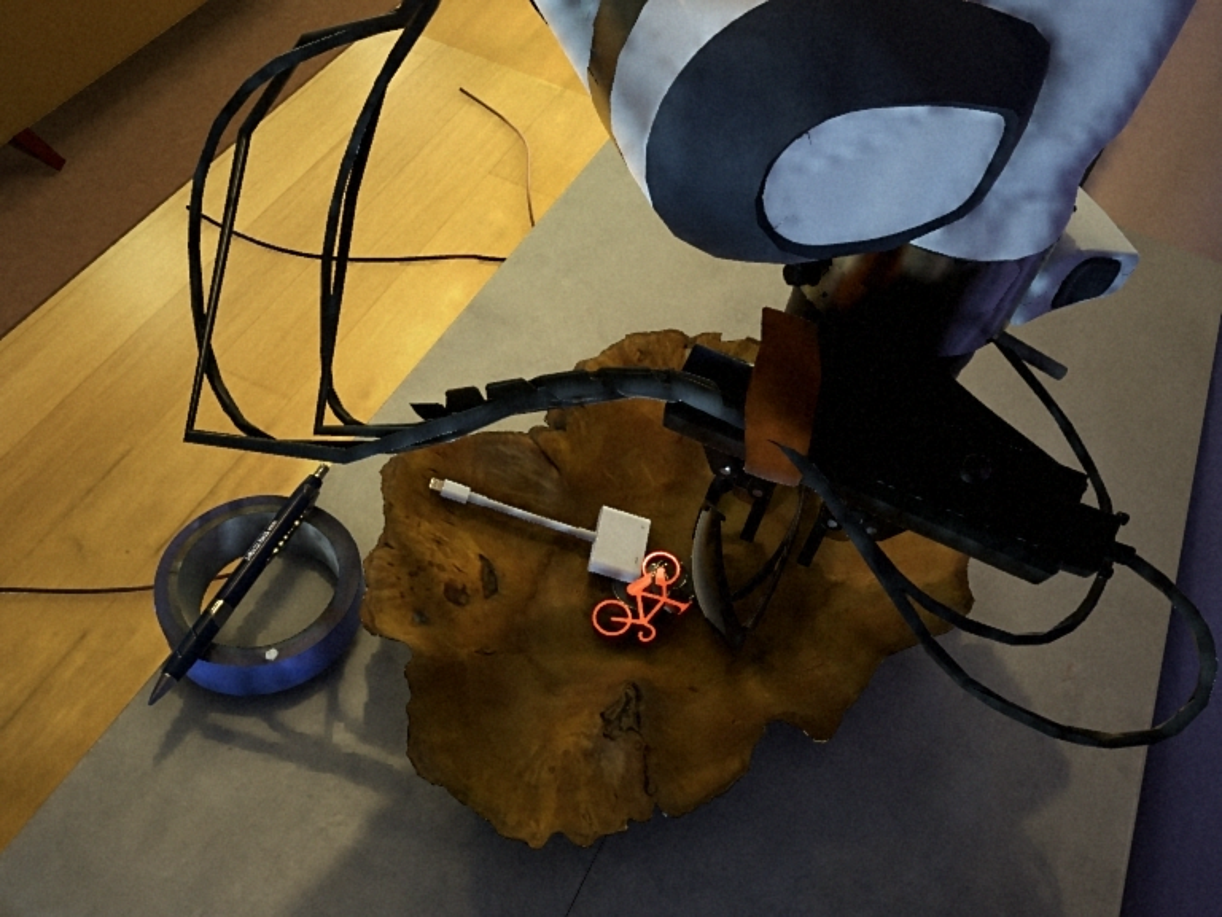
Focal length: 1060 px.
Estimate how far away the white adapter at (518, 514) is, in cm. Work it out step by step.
Real size ≈ 11.3 cm
Endpoints: (429, 488), (644, 552)
Size in the image = √((644 − 429)² + (552 − 488)²) = 224 px
Distance = focal length × real size / size in the image = 1060 × 11.3 / 224 = 53.5 cm
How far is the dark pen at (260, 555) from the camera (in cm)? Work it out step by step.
Real size ≈ 14.1 cm
Endpoints: (149, 704), (328, 466)
Size in the image = √((328 − 149)² + (704 − 466)²) = 298 px
Distance = focal length × real size / size in the image = 1060 × 14.1 / 298 = 50.2 cm
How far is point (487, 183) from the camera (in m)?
1.903
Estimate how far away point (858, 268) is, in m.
0.364
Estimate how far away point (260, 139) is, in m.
1.906
